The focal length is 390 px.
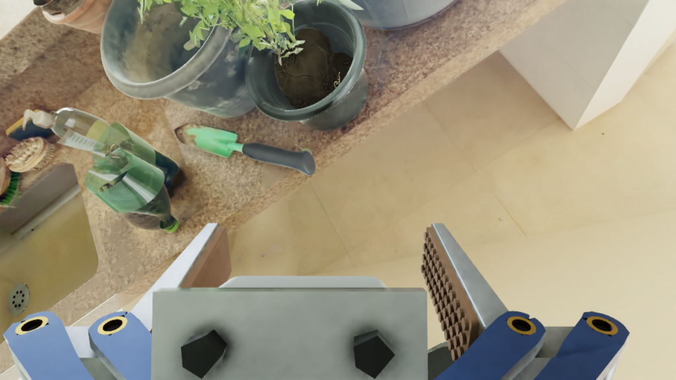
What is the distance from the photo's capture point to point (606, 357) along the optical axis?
0.259 feet

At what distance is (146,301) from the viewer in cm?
10.3

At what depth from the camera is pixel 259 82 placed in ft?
2.110

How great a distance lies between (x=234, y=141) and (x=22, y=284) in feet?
2.621

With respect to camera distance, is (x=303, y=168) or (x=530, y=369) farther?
(x=303, y=168)

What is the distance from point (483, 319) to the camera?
0.097 m

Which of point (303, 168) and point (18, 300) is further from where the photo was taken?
point (18, 300)

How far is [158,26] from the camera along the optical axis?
716mm

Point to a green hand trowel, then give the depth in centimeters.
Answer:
[299, 160], 65.4 centimeters

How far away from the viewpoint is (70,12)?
715 millimetres

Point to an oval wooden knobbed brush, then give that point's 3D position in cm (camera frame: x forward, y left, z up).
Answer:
(17, 161), at (91.9, 76.2, 6.7)

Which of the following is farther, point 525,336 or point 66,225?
point 66,225

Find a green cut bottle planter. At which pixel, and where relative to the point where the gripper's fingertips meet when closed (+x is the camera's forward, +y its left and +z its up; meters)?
[103,182], offset (0.533, 0.417, 0.032)

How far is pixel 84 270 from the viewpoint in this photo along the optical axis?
0.992 m

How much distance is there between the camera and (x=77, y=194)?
1.060 m

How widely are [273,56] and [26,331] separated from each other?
0.639 meters

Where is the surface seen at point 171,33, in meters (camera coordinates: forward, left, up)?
(0.739, 0.318, 0.300)

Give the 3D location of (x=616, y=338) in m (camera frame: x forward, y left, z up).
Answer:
(0.084, -0.061, -0.032)

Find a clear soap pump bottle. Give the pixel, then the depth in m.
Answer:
(86,129), 0.851 m

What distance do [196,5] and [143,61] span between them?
20.6cm
